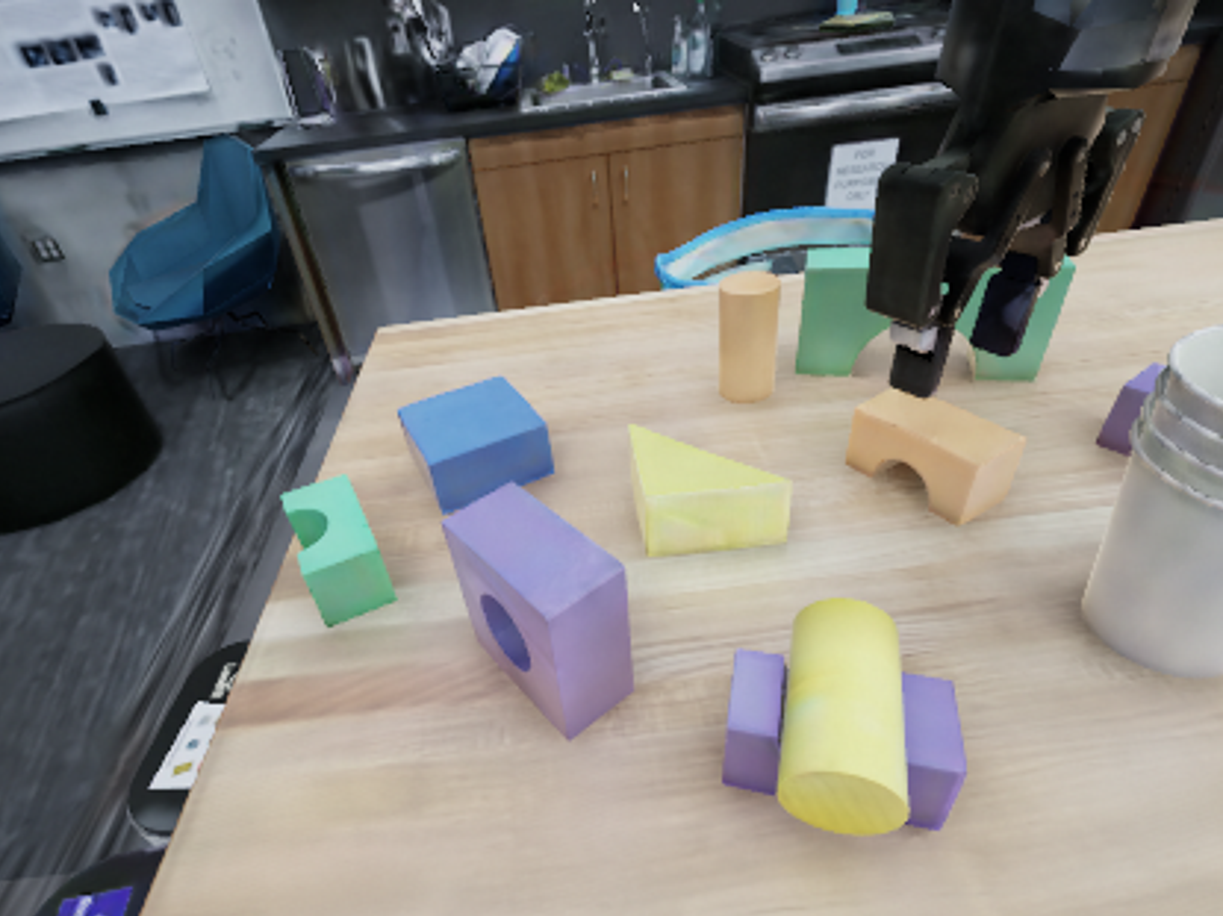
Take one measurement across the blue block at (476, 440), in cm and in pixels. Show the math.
True size ≈ 8.0 cm
Endpoints: (415, 463), (542, 416)
Size in the image = sqrt((542 - 415)^2 + (463 - 416)^2) = 135 px
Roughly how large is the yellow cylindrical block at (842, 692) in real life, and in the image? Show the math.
True size ≈ 8.1 cm
Endpoints: (842, 598), (842, 833)
Size in the image = 833 - 598 = 235 px
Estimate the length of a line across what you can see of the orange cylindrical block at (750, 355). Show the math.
True size ≈ 8.4 cm
Endpoints: (750, 270), (750, 403)
Size in the image = 403 - 270 = 133 px
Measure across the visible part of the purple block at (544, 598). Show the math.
True size ≈ 10.5 cm
Endpoints: (465, 509), (630, 694)
Size in the image = sqrt((630 - 465)^2 + (694 - 509)^2) = 248 px
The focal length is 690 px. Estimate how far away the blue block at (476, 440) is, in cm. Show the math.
Depth = focal length * true size / size in the image = 690 * 8.0 / 135 = 40.9 cm
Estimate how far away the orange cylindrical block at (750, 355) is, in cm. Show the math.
Depth = focal length * true size / size in the image = 690 * 8.4 / 133 = 43.6 cm
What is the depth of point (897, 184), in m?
0.254
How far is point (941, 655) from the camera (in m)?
0.297
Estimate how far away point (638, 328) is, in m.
0.580
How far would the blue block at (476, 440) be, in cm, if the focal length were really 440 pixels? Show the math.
Depth = focal length * true size / size in the image = 440 * 8.0 / 135 = 26.1 cm
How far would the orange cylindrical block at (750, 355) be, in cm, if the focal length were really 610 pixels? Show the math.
Depth = focal length * true size / size in the image = 610 * 8.4 / 133 = 38.5 cm
